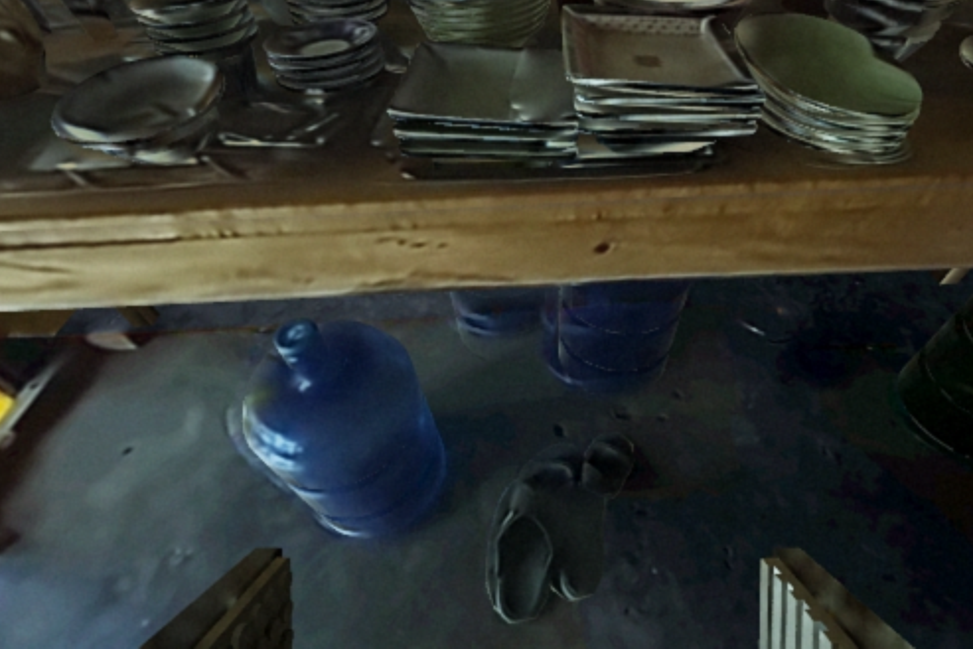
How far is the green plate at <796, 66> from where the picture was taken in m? Approximately 0.352 metres
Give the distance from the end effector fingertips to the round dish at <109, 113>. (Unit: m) Approximately 0.437 metres
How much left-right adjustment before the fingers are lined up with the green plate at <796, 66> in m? Right: 0.202 metres
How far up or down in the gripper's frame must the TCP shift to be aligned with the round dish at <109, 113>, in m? Up: 0.181 metres
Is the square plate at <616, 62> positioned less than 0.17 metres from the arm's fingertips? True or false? False
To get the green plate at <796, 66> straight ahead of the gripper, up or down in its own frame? Up
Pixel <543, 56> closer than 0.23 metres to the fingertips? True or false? False
